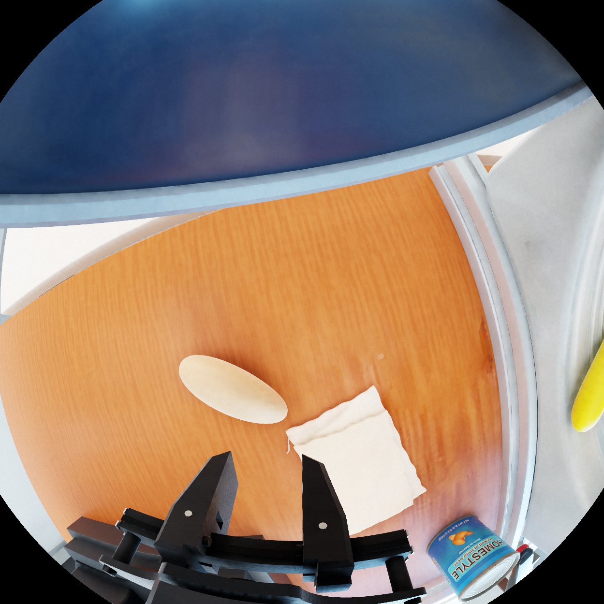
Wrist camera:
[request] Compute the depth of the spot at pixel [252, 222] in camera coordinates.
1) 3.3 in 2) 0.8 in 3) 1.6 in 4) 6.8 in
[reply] 4
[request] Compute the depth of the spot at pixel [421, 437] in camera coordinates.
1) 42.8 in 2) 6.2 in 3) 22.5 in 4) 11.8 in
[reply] 2
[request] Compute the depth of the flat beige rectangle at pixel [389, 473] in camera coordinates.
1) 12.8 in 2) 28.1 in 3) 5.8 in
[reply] 3
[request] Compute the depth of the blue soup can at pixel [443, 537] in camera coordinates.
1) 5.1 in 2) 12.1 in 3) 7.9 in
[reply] 1
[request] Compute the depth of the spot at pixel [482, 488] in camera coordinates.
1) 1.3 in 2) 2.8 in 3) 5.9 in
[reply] 3
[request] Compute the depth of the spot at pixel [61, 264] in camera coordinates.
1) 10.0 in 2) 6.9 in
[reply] 2
